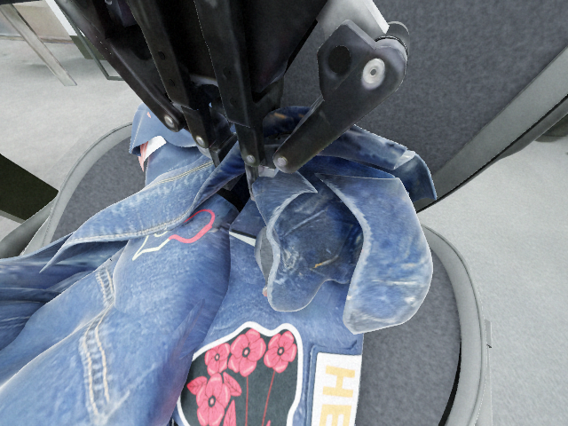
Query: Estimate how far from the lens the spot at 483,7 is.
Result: 6 in
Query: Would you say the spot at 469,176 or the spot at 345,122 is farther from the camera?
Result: the spot at 469,176
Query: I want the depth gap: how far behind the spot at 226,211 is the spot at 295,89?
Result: 5 in
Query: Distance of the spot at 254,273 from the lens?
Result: 7 in
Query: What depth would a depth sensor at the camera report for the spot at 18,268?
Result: 6 in
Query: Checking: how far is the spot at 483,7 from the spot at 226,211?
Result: 11 in
